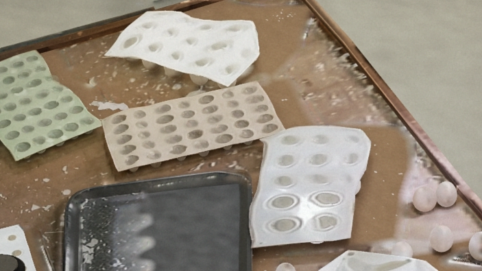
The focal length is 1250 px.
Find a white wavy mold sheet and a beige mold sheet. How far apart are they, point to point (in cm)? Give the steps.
White wavy mold sheet: pixel (171, 42), depth ≈ 251.2 cm
Beige mold sheet: pixel (244, 121), depth ≈ 233.6 cm
Offset in the image plane ≈ 22.1 cm
Depth offset = 251.2 − 233.6 = 17.6 cm
Total distance = √(offset in the image plane² + depth offset²) = √(22.1² + 17.6²) = 28.3 cm
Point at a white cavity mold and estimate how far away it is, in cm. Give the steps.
Pixel: (306, 184)
Opposite edges: (258, 181), (355, 195)
Span in the image = √((355 − 258)² + (195 − 181)²) = 98 px
Real span ≈ 17.3 cm
Depth = focal length × real span ÷ span in the image = 1250 × 17.3 ÷ 98 = 220.7 cm
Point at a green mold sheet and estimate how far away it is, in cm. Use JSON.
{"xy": [23, 76], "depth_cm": 247.8}
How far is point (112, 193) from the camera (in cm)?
220.2
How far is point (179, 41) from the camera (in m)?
2.513
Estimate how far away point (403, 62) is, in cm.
334.4
